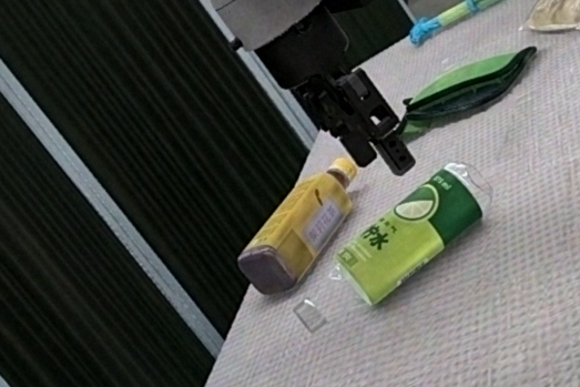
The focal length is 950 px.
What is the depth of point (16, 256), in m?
1.335
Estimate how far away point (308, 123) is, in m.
2.035
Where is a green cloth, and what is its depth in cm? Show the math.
Pixel: (482, 83)
Edge pixels: (403, 114), (528, 59)
Size in pixels = √((528 - 403)² + (114 - 59)²) = 137 px
Real size ≈ 17.3 cm
Distance = focal length × real size / size in pixels = 950 × 17.3 / 137 = 120.0 cm
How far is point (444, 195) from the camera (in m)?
0.871
